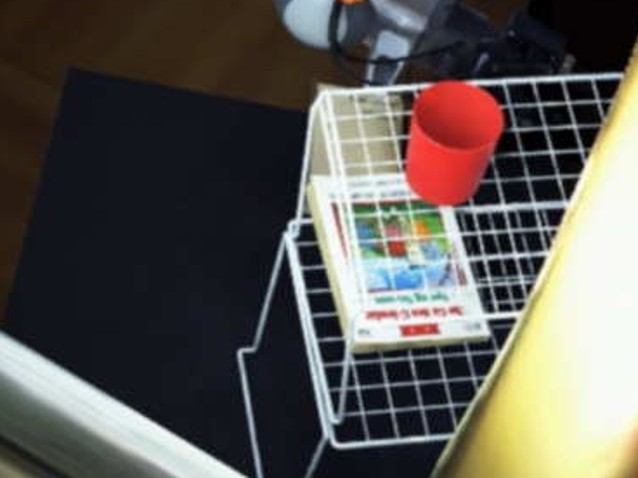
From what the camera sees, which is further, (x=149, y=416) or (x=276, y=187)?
(x=276, y=187)

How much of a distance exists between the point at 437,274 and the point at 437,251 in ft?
0.086

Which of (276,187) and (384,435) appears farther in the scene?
(276,187)

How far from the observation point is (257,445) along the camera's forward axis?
2.184 meters

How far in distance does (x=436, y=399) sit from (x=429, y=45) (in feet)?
1.152

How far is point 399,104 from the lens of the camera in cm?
245.9

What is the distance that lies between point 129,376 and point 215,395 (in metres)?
0.087

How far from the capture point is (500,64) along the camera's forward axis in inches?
88.55

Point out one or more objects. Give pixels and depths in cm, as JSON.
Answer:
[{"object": "white wire shelf", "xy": [533, 80], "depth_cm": 200.3}, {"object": "red plastic cup", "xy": [439, 120], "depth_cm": 191.9}, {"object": "white wire rack", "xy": [323, 409], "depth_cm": 199.7}]

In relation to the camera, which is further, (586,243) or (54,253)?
(54,253)

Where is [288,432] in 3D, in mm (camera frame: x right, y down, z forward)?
(-30, 188, 2203)

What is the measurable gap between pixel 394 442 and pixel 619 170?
0.598 metres

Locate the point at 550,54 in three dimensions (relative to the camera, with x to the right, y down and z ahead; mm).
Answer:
(227, -181, 2221)

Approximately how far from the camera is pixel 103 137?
239.4cm

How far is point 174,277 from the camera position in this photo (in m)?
2.296

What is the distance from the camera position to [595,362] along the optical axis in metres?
1.525

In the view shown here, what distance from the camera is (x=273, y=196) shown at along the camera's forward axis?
2.379m

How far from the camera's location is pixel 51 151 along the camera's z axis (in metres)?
2.372
